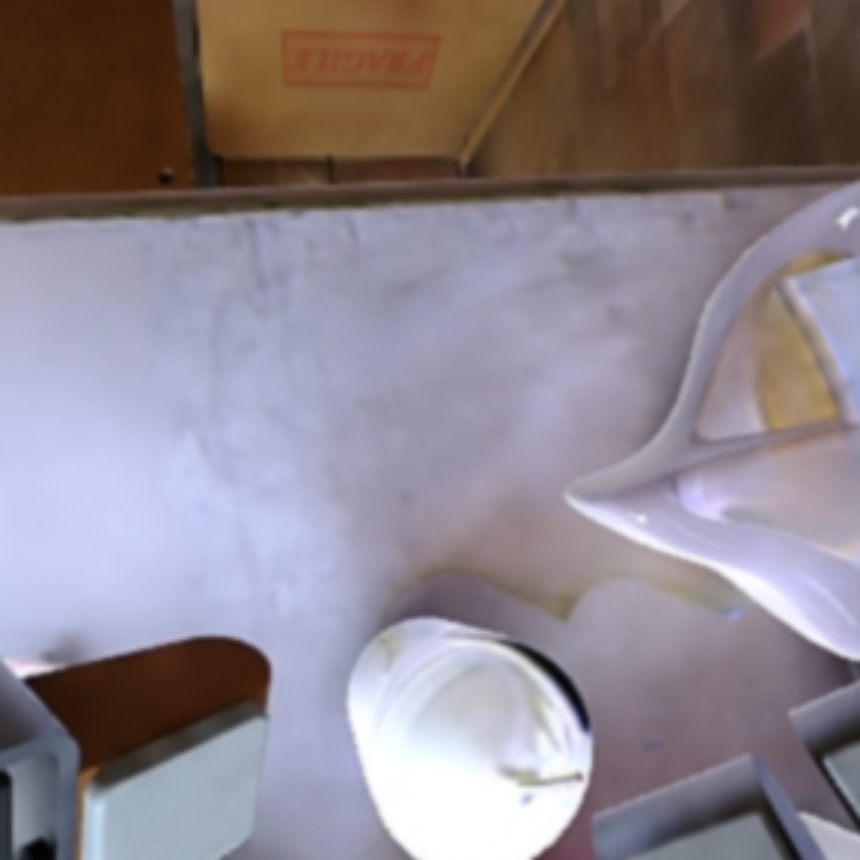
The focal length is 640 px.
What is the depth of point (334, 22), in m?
0.471
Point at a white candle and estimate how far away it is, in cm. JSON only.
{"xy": [492, 793], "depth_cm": 9.3}
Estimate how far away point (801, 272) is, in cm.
13.0
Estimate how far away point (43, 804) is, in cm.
6.9
